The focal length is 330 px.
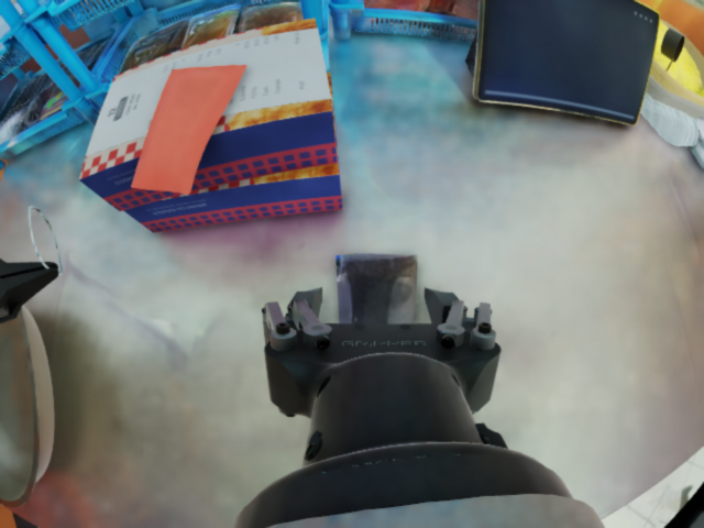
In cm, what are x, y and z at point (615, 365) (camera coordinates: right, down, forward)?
(24.0, 9.3, 22.0)

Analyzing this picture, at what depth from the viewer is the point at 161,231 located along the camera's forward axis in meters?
0.265

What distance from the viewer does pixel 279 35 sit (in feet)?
0.636

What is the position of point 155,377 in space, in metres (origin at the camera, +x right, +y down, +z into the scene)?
(-0.164, 0.095, 0.228)

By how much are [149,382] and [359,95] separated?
33.7cm

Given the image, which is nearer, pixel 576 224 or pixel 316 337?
pixel 316 337

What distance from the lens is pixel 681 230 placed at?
0.258 metres

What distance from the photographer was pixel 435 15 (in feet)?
0.962

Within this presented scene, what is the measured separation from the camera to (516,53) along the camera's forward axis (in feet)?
0.845

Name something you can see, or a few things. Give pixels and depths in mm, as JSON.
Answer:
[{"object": "blue plastic rack", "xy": [344, 13], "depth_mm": 299}, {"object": "snack box", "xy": [294, 106], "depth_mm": 170}]

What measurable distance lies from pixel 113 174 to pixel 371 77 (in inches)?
10.66

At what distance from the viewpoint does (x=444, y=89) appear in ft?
1.016

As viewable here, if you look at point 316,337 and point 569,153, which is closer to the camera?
point 316,337

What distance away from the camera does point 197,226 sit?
0.869ft

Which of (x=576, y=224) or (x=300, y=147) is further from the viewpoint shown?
(x=576, y=224)

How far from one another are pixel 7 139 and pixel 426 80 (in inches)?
24.81

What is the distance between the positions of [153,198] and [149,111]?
65 millimetres

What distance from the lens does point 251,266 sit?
25.4 cm
